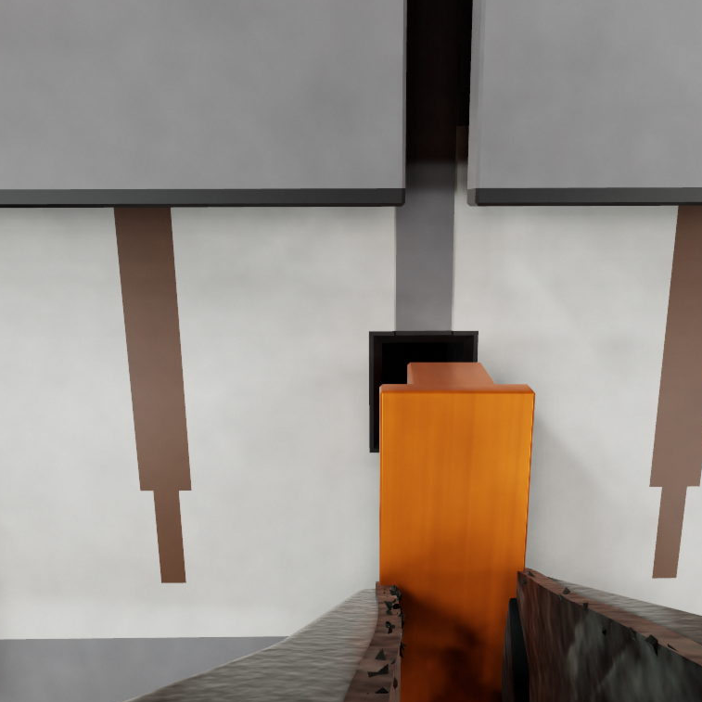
What's the distance between the surface at <304, 596> and the surface at <290, 318>? [cm] Just the number. 3.4
Distance of the surface at <304, 596> from camera < 20cm? (Y/N) Y.
How far is the surface at <409, 144> away from the surface at <555, 411>? [cm] Just the number. 3.4
Find the distance between the surface at <403, 212> and the camera. [cm] Just the number. 8.1
Roughly how far is the surface at <403, 212> from the surface at <22, 54> in the actual scene? [cm] Just the number. 3.8
Could you estimate how far the surface at <555, 411> is from the camera? [cm] Just the number. 8.5
From the viewpoint of this shot, is the surface at <22, 54> under 3cm away? (Y/N) N.
